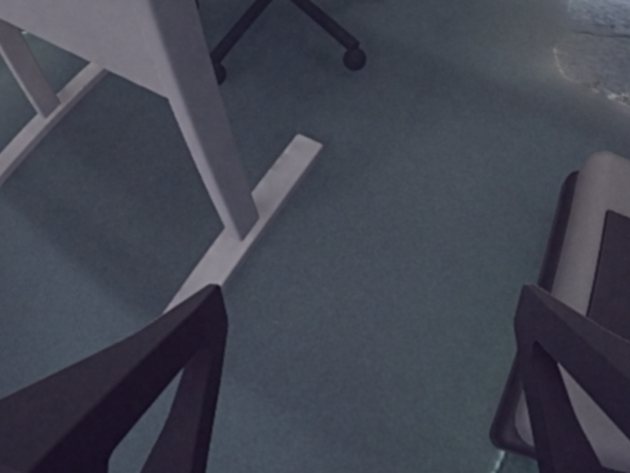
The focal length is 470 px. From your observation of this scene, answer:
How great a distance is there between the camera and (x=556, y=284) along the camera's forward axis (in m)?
0.580

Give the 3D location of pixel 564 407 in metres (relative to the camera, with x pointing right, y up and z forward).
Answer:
(0.055, -0.041, 0.092)

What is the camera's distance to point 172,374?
0.087m

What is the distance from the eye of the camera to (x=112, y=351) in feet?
0.253

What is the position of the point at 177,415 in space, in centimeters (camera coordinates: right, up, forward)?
(-3.2, -4.1, 10.0)

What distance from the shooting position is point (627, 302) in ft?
1.660

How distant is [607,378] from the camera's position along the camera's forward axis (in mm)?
66

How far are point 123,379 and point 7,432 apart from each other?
0.021m

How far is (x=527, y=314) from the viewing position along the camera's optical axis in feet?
0.343

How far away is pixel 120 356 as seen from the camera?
76mm

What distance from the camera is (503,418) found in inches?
21.93

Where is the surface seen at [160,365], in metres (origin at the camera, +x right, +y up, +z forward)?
(-0.029, -0.024, 0.082)

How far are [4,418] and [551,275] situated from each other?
702mm

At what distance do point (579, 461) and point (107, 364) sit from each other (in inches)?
3.78

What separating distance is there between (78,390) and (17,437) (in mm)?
14

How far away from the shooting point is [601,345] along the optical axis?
0.072m
